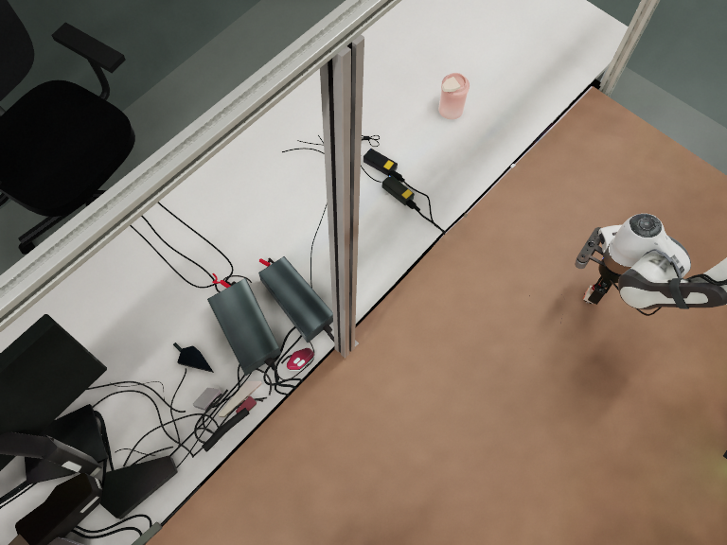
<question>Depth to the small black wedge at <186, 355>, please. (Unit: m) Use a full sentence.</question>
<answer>The camera is separated from the small black wedge at <186, 355> by 1.88 m.</answer>
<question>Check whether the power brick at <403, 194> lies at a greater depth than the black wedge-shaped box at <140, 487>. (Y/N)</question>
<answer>Y</answer>
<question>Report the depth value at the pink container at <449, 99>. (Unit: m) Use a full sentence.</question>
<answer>The z-distance from the camera to the pink container at <449, 99> is 2.15 m.</answer>
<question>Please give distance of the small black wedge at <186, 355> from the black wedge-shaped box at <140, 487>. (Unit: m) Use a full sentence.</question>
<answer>The actual distance between the small black wedge at <186, 355> and the black wedge-shaped box at <140, 487> is close to 0.35 m.</answer>
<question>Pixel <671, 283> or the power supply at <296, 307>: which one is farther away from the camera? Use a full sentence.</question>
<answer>Looking at pixel <671, 283> and the power supply at <296, 307>, the one further back is the power supply at <296, 307>.</answer>
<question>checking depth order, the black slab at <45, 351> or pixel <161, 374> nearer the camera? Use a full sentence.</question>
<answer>Between the black slab at <45, 351> and pixel <161, 374>, the one more in the foreground is the black slab at <45, 351>.</answer>
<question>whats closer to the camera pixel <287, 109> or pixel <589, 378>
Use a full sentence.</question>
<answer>Between pixel <287, 109> and pixel <589, 378>, the one more in the foreground is pixel <589, 378>.</answer>
